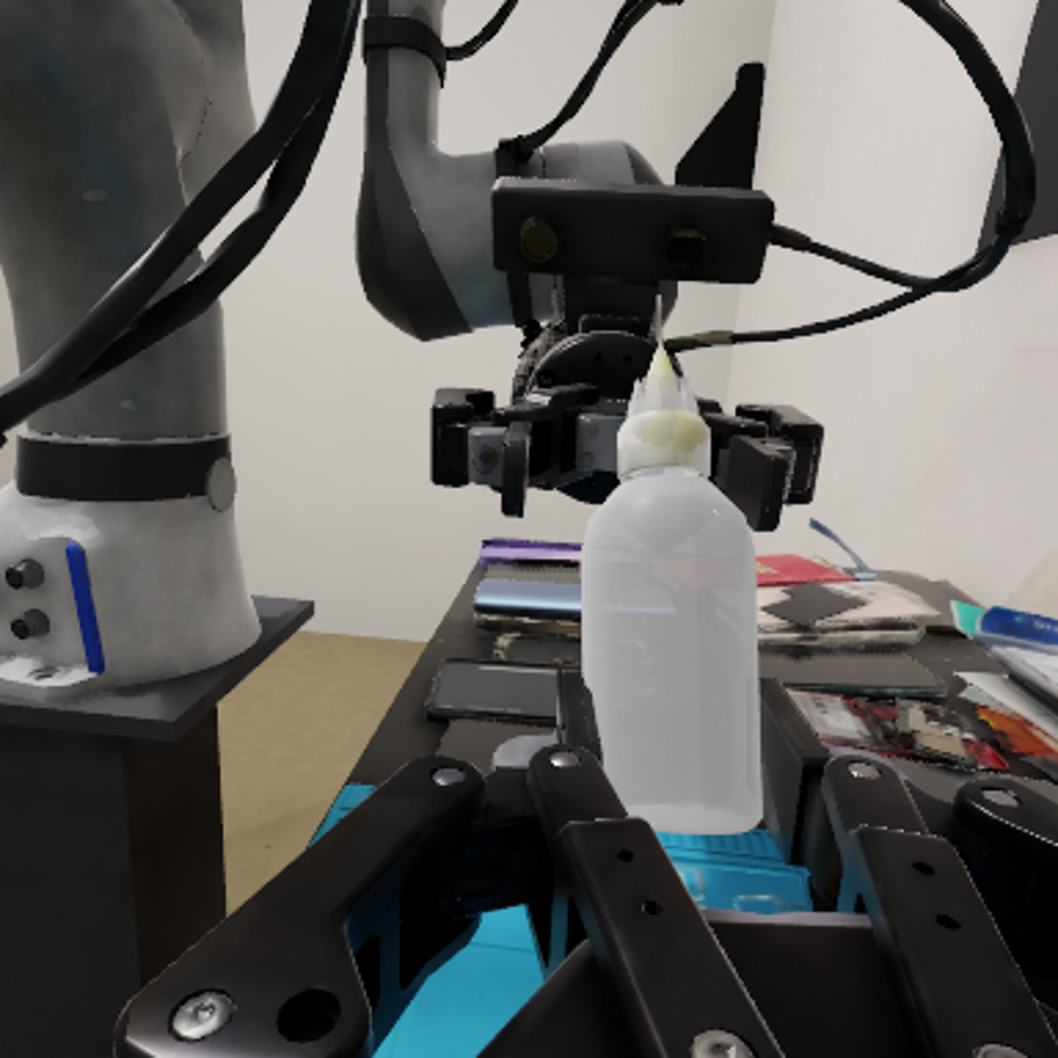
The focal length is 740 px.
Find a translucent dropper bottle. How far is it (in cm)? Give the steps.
Location: (695, 706)
Edges: (581, 654), (757, 649)
Apparent size = √((757 − 581)² + (654 − 649)²) = 176 px
Real size ≈ 3.5 cm
Distance = focal length × real size ÷ apparent size = 740 × 3.5 ÷ 176 = 14.7 cm
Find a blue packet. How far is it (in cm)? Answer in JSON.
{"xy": [1042, 635], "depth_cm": 56.0}
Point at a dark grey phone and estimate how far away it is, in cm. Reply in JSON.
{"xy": [486, 692], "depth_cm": 47.0}
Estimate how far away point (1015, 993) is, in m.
0.072
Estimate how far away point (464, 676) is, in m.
0.492
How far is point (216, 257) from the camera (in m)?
0.116
